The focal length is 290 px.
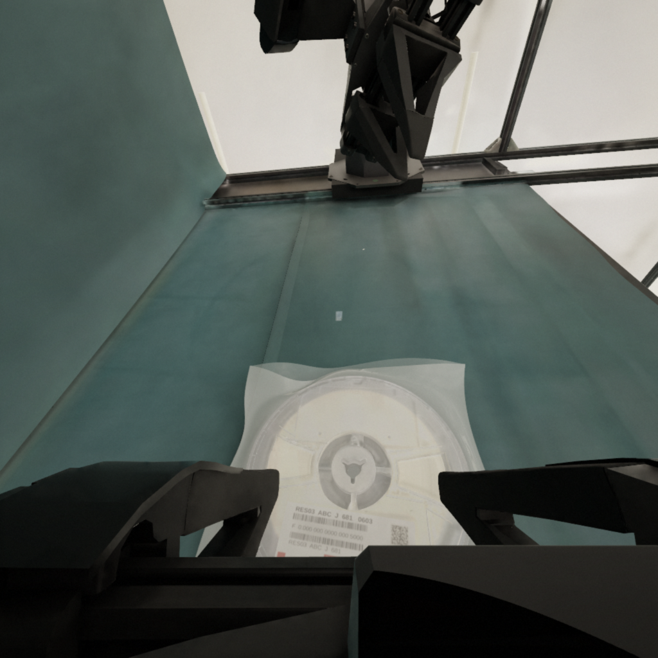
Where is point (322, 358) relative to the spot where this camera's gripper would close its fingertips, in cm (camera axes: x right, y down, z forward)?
(-2.0, -2.7, 21.7)

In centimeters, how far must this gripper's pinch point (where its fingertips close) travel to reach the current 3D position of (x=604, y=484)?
8.0

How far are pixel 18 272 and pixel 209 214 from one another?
1.330 feet

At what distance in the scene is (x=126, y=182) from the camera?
461 mm

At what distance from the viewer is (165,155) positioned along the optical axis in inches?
22.01

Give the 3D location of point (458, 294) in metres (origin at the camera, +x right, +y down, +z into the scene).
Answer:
(0.174, -0.046, 0.390)

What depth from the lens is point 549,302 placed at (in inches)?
14.36

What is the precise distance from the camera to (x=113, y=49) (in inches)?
17.47

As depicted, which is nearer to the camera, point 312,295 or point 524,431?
point 524,431

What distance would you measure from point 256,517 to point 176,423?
0.782 feet

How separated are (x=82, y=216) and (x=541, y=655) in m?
0.526

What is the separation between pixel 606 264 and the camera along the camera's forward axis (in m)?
0.407

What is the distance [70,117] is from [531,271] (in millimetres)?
648

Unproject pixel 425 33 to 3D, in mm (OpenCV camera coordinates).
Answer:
(70, -213, 209)

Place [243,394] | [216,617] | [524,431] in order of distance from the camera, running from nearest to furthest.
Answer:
[216,617]
[524,431]
[243,394]

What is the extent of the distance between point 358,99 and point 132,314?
398mm

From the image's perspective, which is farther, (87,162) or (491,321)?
(87,162)

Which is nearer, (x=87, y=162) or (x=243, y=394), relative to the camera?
(x=243, y=394)

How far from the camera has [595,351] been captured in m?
0.307

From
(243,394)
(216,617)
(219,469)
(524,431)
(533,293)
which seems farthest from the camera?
(533,293)

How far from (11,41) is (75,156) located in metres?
0.107

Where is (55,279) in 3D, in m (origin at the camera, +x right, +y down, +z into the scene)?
(-0.326, -0.059, 0.345)

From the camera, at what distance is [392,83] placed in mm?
214

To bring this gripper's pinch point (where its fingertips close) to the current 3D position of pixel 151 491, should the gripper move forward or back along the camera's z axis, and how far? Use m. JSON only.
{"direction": "back", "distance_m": 0.075}

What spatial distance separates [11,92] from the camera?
30.8 centimetres

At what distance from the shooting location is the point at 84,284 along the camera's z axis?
1.250ft

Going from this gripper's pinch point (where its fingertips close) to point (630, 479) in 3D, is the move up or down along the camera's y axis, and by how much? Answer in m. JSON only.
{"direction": "up", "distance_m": 0.034}
